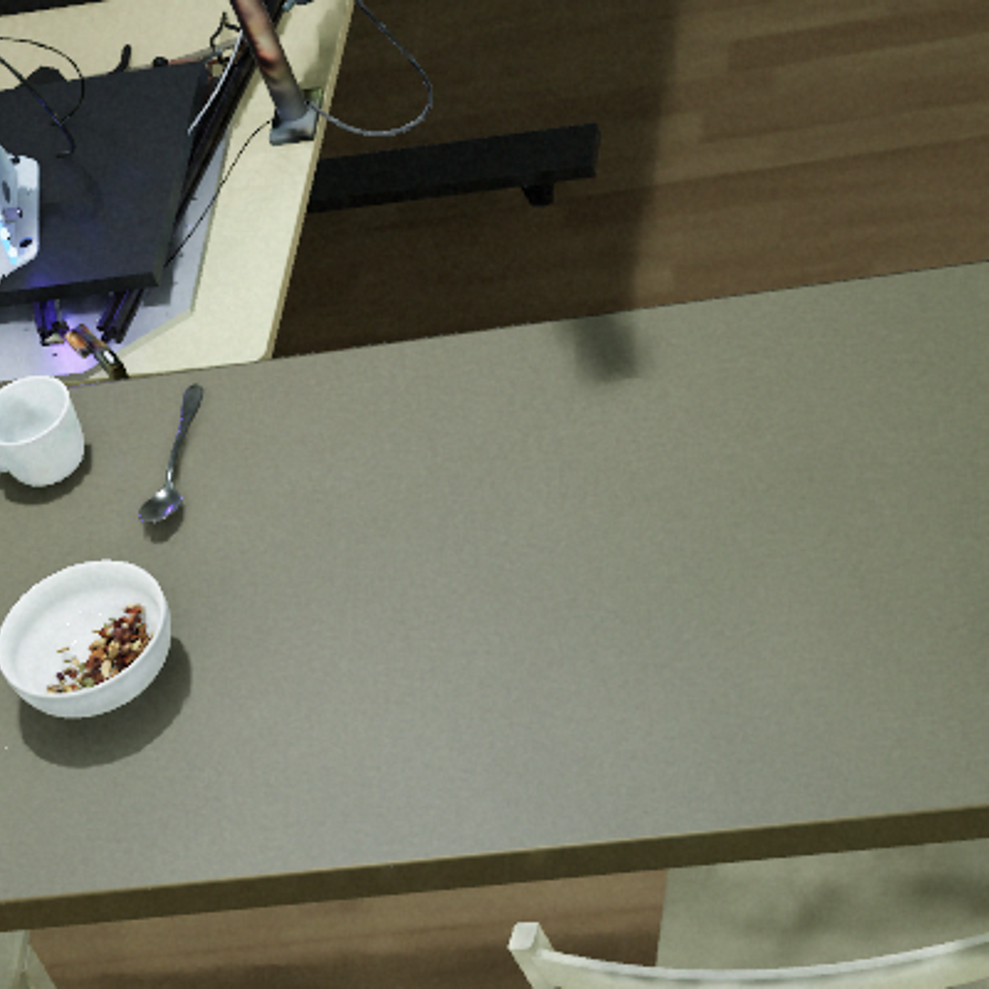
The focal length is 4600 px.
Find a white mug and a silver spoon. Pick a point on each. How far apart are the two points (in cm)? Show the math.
White mug: pixel (33, 414), depth ~ 445.5 cm
Silver spoon: pixel (166, 495), depth ~ 436.0 cm
Gap in the image plane ~ 15.2 cm
Depth gap = 445.5 - 436.0 = 9.5 cm
Total distance = sqrt(gap in the image plane**2 + depth gap**2) = sqrt(15.2**2 + 9.5**2) = 17.9 cm
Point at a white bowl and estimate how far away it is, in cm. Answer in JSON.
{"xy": [90, 592], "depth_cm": 424.7}
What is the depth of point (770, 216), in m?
5.705
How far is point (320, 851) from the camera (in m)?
3.991
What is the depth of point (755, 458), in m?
4.139
